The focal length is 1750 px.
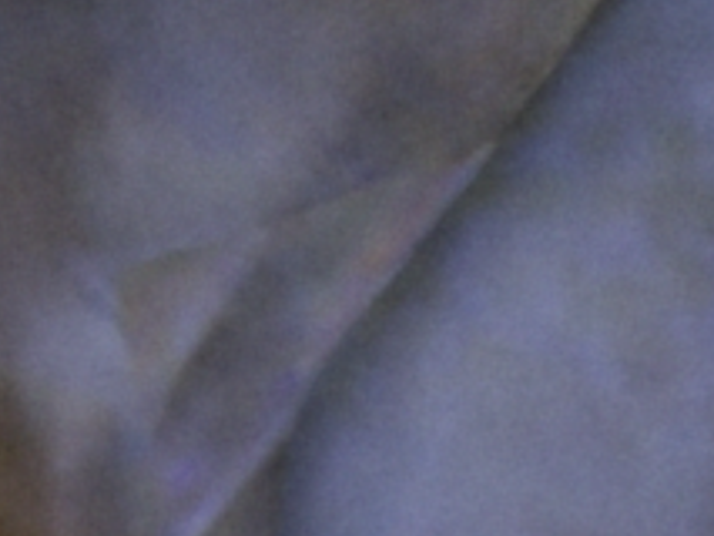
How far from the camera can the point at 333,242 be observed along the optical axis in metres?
0.153

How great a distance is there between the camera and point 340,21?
127mm

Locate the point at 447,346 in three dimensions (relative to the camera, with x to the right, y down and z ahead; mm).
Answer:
(9, 8, 183)

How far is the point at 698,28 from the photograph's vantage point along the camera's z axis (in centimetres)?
16.6

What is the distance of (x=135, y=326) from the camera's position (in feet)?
0.470

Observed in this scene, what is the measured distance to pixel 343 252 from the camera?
15.7 centimetres

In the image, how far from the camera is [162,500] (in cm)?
16.6

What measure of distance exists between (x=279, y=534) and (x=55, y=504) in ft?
0.143

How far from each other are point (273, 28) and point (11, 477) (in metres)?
0.049

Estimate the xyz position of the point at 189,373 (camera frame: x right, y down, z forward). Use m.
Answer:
(-0.014, 0.009, 0.154)

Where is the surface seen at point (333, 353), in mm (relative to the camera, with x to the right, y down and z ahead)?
(-2, 9, 186)

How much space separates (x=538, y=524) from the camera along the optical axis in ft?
0.617

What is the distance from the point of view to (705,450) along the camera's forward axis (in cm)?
18.1

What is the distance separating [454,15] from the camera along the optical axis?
5.35 inches
